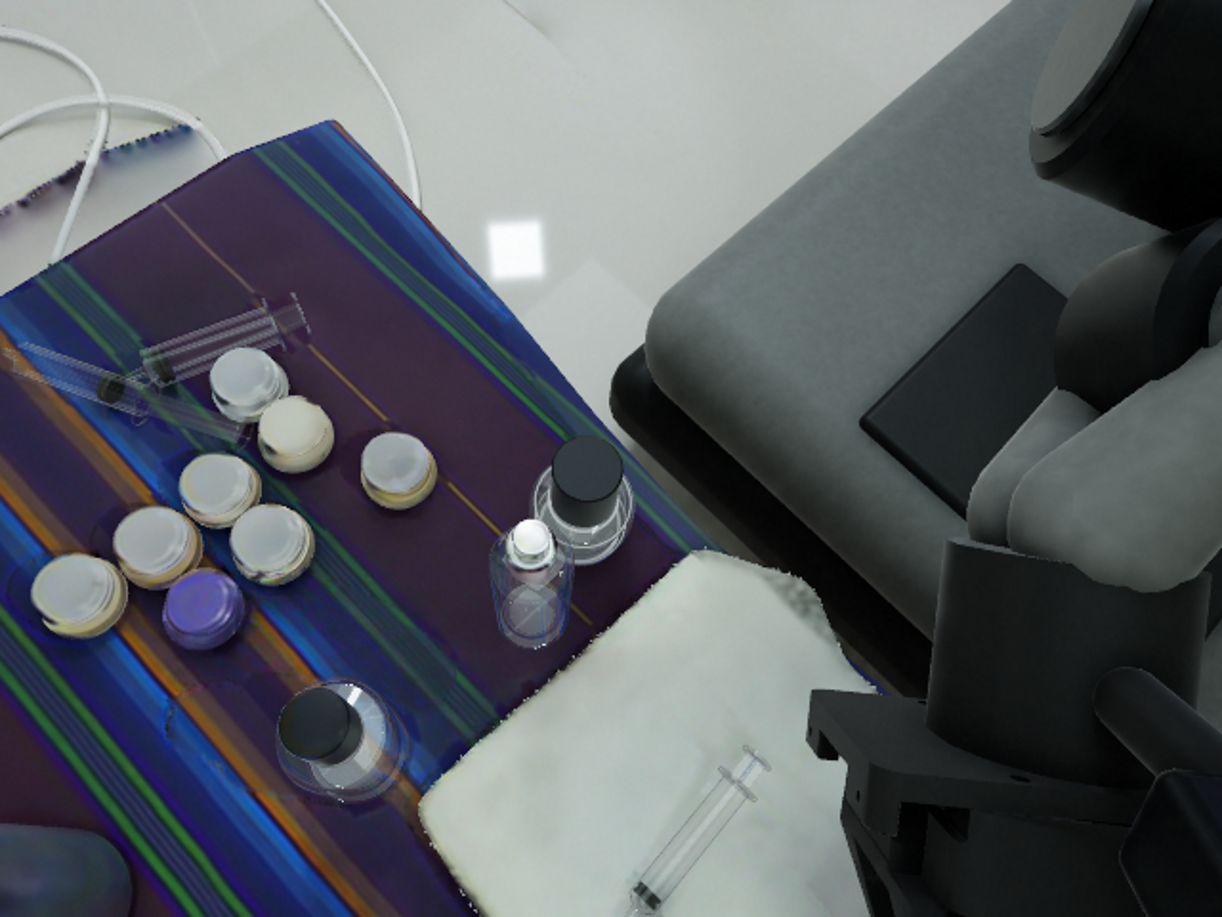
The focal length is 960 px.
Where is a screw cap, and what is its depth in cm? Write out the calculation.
Pixel: (401, 472)
Opposite edges: (399, 431), (399, 510)
Apparent size = 510 − 431 = 79 px
True size ≈ 3.5 cm
Depth = focal length × true size ÷ apparent size = 960 × 3.5 ÷ 79 = 42.5 cm
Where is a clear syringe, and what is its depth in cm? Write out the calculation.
Pixel: (715, 803)
Opposite edges: (632, 902), (762, 756)
Apparent size = √((762 − 632)² + (902 − 756)²) = 195 px
True size ≈ 7.5 cm
Depth = focal length × true size ÷ apparent size = 960 × 7.5 ÷ 195 = 36.9 cm
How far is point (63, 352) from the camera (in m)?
0.446
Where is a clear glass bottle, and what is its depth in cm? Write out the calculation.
Pixel: (543, 612)
Opposite edges: (491, 587), (572, 587)
Apparent size = 572 − 491 = 81 px
True size ≈ 2.9 cm
Depth = focal length × true size ÷ apparent size = 960 × 2.9 ÷ 81 = 34.4 cm
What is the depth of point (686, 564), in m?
0.422
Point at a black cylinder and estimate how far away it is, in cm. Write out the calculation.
Pixel: (589, 459)
Opposite edges: (549, 481), (620, 481)
Apparent size = 620 − 549 = 71 px
True size ≈ 2.7 cm
Depth = focal length × true size ÷ apparent size = 960 × 2.7 ÷ 71 = 36.5 cm
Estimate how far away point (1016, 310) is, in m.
0.542
